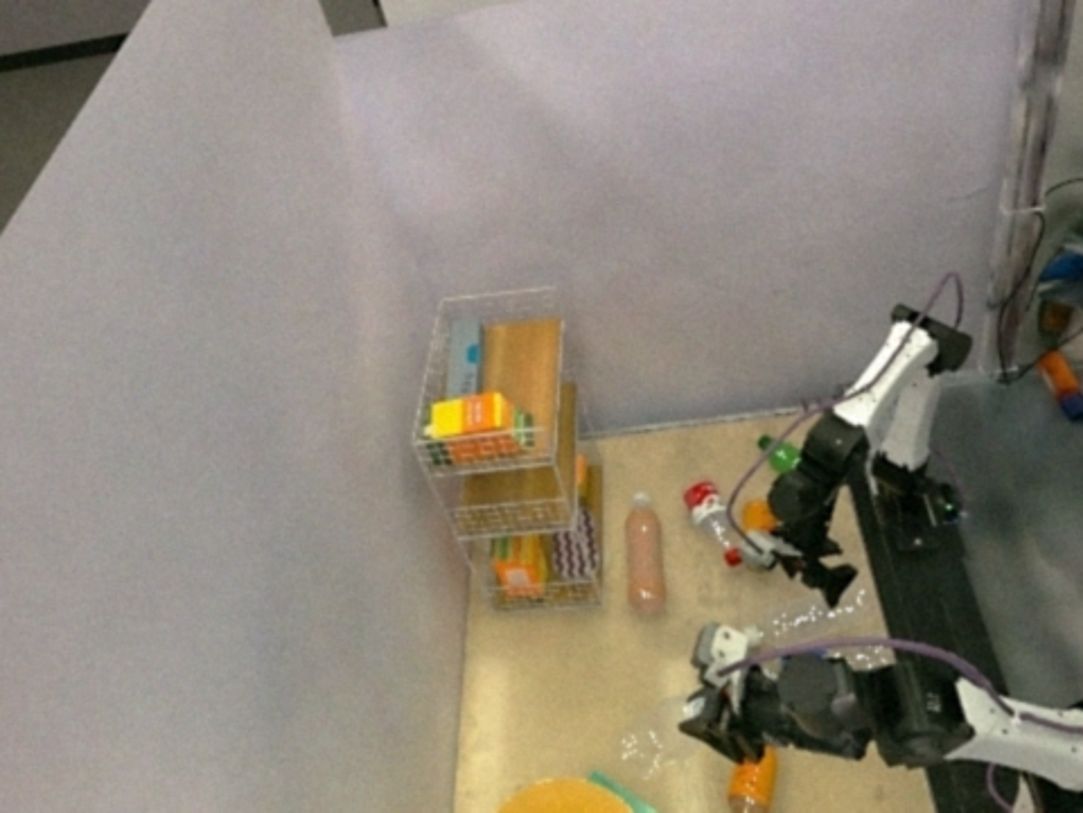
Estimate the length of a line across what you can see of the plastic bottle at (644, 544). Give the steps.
Physical span ≈ 20.7 cm
Edge pixels: (643, 499), (648, 614)
Apparent span = √((648 − 643)² + (614 − 499)²) = 115 px
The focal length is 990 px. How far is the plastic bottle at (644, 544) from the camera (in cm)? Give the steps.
Depth = focal length × physical span ÷ apparent span = 990 × 20.7 ÷ 115 = 178.2 cm
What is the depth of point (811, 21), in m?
1.462
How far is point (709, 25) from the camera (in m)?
1.464
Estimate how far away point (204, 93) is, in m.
1.031
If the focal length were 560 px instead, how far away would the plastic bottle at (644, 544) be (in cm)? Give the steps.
Depth = focal length × physical span ÷ apparent span = 560 × 20.7 ÷ 115 = 100.8 cm
